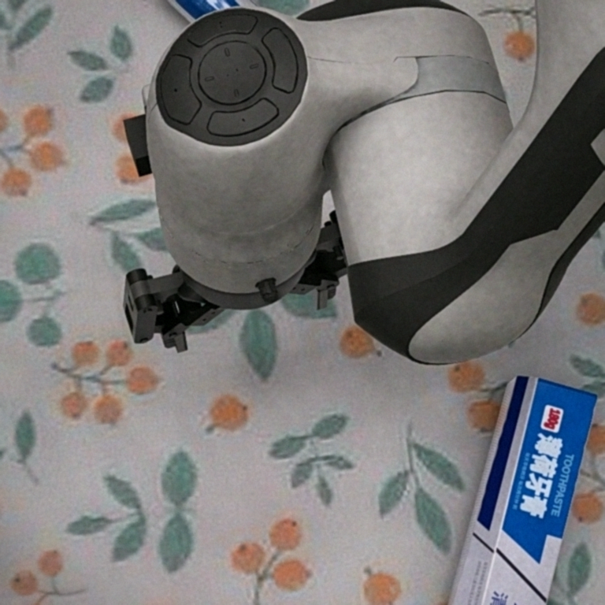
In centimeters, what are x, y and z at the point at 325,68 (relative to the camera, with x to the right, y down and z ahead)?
(1.1, -10.7, 82.5)

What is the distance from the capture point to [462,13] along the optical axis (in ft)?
2.89

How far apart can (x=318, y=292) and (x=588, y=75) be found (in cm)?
41.4

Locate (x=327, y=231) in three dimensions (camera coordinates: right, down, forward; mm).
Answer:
(14, -42, 1047)

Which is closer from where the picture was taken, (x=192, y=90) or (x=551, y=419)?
(x=192, y=90)

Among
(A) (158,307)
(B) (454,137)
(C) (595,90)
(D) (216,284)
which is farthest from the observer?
(A) (158,307)

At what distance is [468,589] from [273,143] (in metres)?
0.43

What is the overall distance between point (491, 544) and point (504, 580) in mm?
24

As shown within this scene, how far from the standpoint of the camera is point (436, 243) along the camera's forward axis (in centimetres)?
81.6

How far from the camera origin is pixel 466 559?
114.6 cm

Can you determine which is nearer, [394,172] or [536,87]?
[536,87]

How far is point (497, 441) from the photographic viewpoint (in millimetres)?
1167

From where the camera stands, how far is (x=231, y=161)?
819 millimetres

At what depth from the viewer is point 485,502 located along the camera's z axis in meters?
1.15

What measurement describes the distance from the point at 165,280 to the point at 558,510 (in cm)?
30.3

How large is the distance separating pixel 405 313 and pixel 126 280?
258 mm

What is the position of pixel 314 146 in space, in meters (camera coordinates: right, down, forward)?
(0.006, -0.074, 0.850)

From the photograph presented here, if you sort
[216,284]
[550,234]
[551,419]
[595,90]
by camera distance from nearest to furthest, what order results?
[595,90] < [550,234] < [216,284] < [551,419]

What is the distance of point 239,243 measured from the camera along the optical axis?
0.91 m

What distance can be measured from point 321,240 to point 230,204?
19.7 centimetres

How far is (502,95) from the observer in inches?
34.53

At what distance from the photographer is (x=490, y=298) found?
0.82 meters

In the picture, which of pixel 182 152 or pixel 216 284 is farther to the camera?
pixel 216 284
